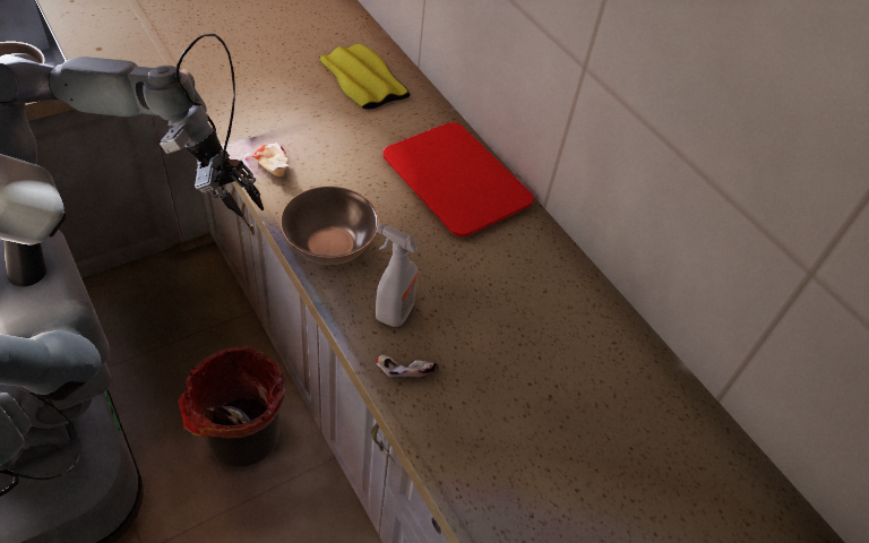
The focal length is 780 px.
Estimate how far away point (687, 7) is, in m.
1.29
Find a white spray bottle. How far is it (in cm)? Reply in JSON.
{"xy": [396, 312], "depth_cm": 155.8}
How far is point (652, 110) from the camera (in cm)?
144.2
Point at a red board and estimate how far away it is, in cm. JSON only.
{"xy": [465, 195], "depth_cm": 185.3}
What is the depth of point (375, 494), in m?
1.92
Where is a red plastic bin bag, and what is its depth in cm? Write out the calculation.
Position in the image: (203, 391)
Opposite edges: (184, 392), (284, 392)
Apparent size = 284 - 184 = 100 px
Physical size ≈ 25.9 cm
Distance from the camera = focal length · physical size / apparent size = 780 · 25.9 / 100 = 202.0 cm
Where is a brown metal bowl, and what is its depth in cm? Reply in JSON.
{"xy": [346, 217], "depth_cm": 176.4}
